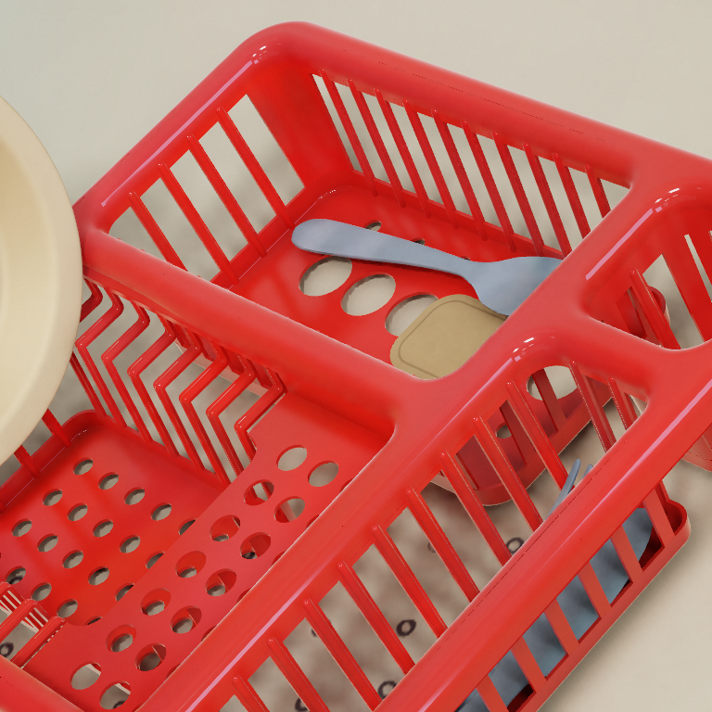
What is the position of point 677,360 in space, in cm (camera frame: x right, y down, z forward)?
(9.5, 0.1, 82.3)

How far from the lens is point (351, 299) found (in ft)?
3.337

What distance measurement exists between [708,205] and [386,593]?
16.4 centimetres

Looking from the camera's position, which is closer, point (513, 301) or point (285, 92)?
point (513, 301)

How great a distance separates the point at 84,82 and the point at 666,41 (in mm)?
272

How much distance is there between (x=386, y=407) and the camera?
0.864 meters

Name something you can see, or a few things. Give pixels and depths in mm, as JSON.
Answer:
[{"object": "spoon", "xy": [498, 277], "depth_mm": 979}, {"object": "red dish rack", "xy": [375, 439], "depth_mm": 883}]

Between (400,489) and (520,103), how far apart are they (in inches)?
6.48

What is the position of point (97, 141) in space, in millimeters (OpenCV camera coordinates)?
(-107, -89, 1154)

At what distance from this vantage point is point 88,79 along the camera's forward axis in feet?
3.900

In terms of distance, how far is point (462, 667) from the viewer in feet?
2.556

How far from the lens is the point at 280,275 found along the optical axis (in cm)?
103.6

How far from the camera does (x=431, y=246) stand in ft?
3.322

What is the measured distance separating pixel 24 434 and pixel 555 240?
0.659 feet

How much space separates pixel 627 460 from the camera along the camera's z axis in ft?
2.638

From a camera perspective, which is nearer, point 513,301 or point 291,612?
point 291,612

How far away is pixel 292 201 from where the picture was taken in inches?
41.36

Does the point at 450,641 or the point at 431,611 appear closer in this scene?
the point at 450,641
